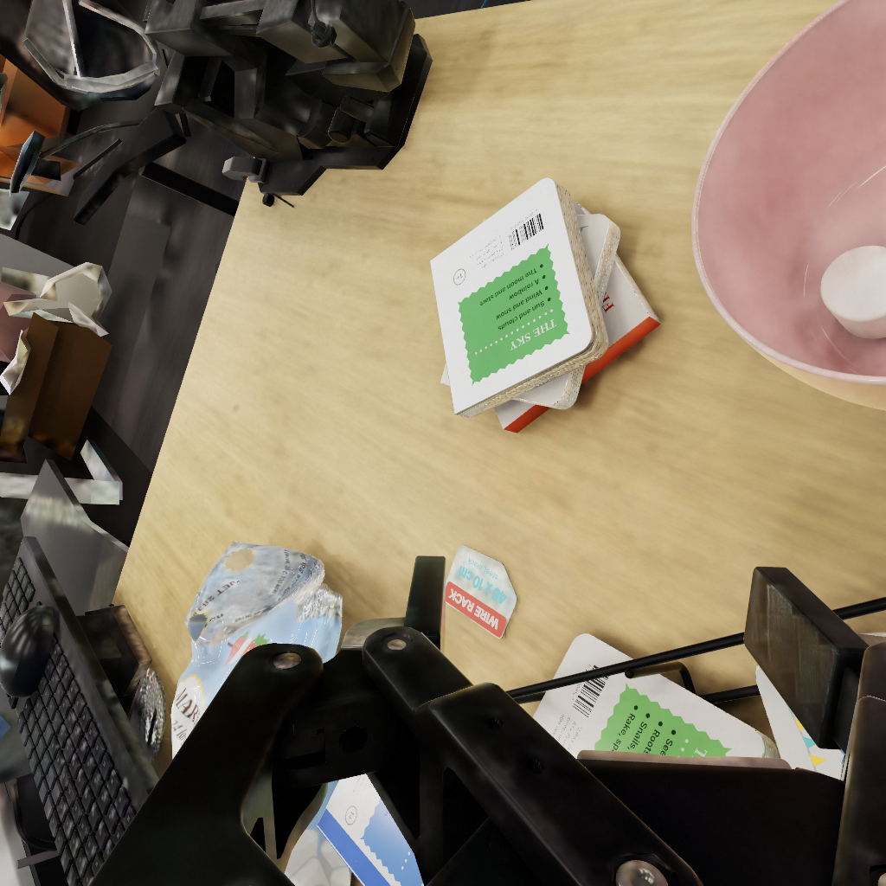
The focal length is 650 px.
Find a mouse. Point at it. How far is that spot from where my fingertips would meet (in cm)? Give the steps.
Where the fingertips would meet: pixel (589, 581), depth ≈ 16.6 cm
Mouse: pixel (38, 629), depth ≈ 61.0 cm
Ahead = object depth − fingertip depth = 61.0 − 16.6 = 44.4 cm
Right of the fingertips ≈ -41.9 cm
Down from the fingertips ≈ 14.0 cm
Distance = √(ahead² + right² + down²) = √(44.4² + (-41.9)² + 14.0²) = 62.6 cm
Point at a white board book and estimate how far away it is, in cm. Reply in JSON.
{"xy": [519, 272], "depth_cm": 33.3}
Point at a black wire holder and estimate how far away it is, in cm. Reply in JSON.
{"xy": [632, 665], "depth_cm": 24.8}
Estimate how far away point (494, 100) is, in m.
0.425
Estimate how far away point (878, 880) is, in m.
0.064
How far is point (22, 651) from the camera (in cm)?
60.3
